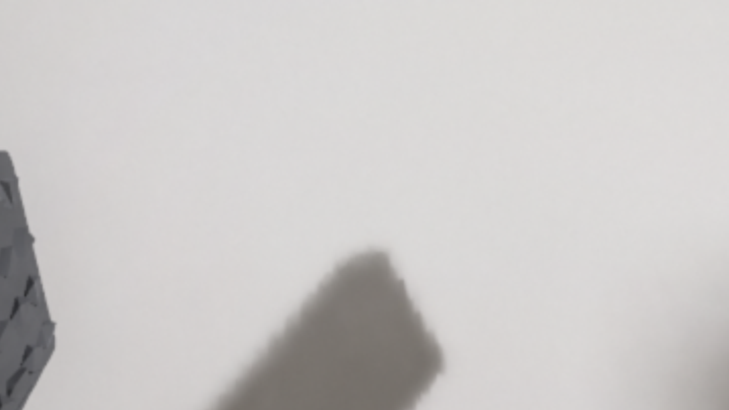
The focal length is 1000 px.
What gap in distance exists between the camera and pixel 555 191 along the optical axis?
0.175 meters

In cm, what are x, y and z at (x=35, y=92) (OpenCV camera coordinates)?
(-5.6, -1.9, 17.5)

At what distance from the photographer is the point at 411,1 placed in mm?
179

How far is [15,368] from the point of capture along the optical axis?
0.104 metres

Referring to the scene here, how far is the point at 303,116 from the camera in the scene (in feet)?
0.576

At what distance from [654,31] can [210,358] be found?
3.86 inches

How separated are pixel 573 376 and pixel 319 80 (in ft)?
0.224

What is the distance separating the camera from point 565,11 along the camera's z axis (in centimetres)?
17.9

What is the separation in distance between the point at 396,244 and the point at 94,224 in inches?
2.01

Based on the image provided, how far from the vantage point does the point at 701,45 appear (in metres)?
0.179

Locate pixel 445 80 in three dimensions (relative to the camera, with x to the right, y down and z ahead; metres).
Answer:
(0.015, -0.022, 0.177)

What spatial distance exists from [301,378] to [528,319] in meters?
0.040

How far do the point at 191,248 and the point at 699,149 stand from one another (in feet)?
0.301

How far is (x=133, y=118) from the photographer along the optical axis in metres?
0.175

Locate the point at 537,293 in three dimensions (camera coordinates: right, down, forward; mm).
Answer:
(30, 15, 173)

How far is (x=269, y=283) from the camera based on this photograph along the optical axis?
17.2 cm

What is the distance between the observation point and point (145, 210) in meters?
0.173

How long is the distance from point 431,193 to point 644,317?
0.044 meters
